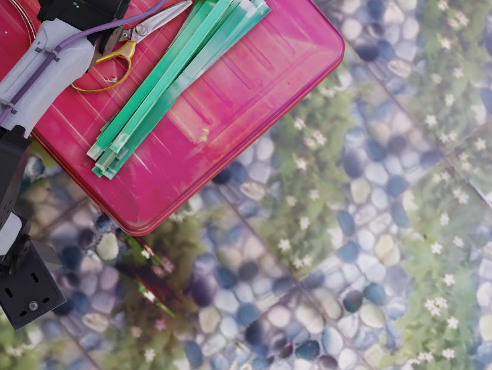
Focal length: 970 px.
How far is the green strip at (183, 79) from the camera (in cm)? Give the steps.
Real size ≈ 30.7 cm
Edges: (117, 158), (250, 1)
Size in pixels = √((250 - 117)² + (158 - 1)²) = 206 px
Depth = focal length · real size / size in pixels = 970 · 30.7 / 206 = 144.6 cm
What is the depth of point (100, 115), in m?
1.415
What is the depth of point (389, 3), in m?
2.035
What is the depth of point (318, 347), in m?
1.915
